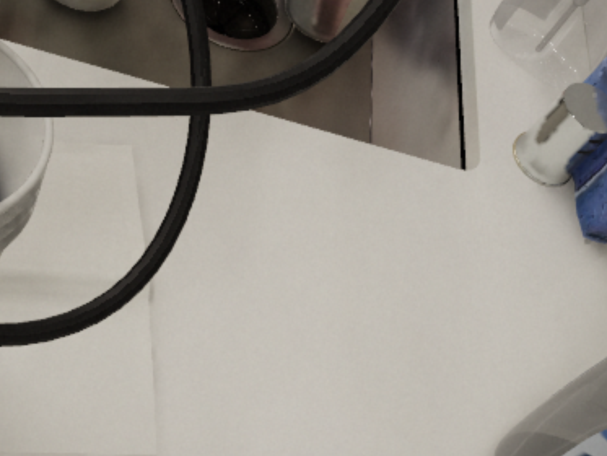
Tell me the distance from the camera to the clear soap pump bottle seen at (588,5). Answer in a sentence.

The depth is 70.6 cm.

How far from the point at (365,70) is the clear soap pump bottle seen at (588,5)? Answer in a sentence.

They're about 27.8 cm apart.

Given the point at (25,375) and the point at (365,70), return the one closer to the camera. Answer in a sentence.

The point at (25,375) is in front.

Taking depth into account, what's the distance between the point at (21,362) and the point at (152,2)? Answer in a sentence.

My estimate is 48.1 cm.

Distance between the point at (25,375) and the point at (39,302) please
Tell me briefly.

roughly 4.1 cm

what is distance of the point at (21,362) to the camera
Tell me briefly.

Depth: 50.4 cm.

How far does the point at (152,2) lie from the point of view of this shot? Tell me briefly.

91.1 cm, roughly.

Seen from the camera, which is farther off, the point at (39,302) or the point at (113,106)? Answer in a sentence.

My answer is the point at (39,302).

